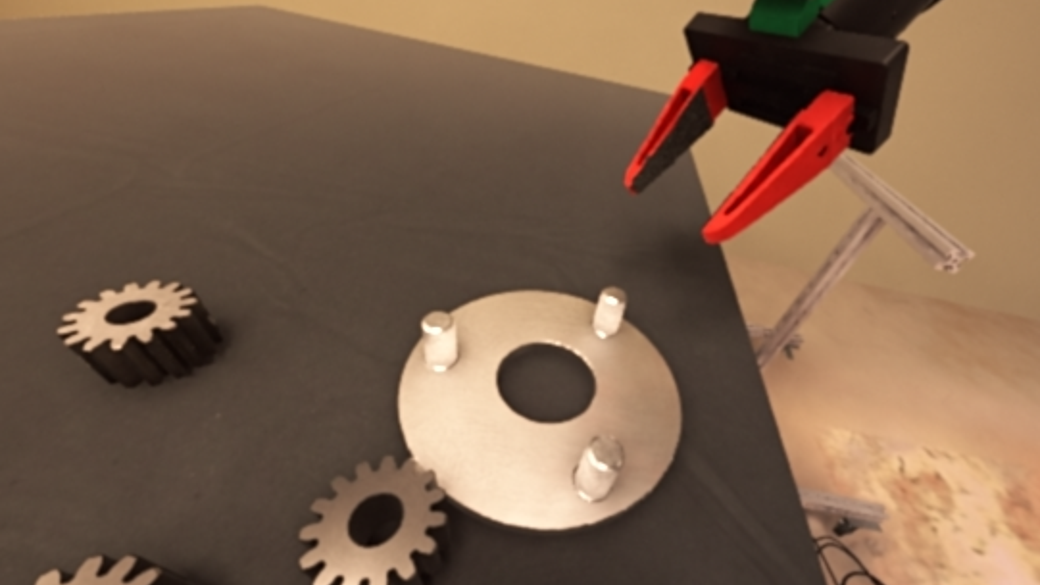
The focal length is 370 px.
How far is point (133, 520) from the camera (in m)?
0.126
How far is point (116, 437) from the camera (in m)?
0.144
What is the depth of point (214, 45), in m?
0.530
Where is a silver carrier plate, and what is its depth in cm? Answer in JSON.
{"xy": [629, 453], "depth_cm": 16.5}
